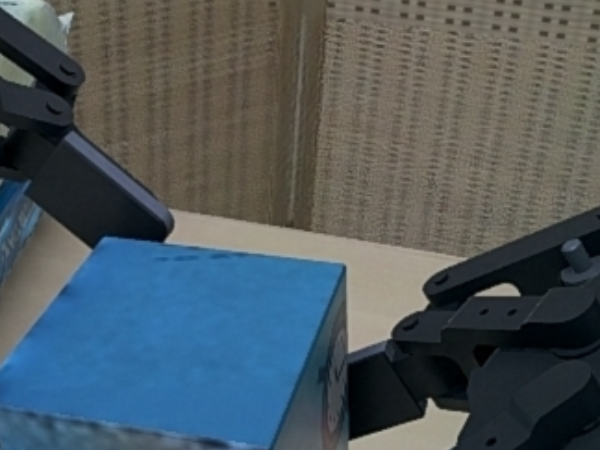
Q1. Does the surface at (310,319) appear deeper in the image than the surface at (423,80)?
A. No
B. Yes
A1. A. No

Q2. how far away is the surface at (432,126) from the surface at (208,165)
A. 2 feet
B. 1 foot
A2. B. 1 foot

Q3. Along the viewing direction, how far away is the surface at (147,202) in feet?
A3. 1 foot

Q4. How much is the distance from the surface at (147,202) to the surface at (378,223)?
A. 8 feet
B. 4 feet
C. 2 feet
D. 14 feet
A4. B. 4 feet

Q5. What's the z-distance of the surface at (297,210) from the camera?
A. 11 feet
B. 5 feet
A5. B. 5 feet

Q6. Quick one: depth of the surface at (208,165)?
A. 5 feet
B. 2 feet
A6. A. 5 feet

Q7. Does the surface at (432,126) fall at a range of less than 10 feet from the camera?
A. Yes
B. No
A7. A. Yes

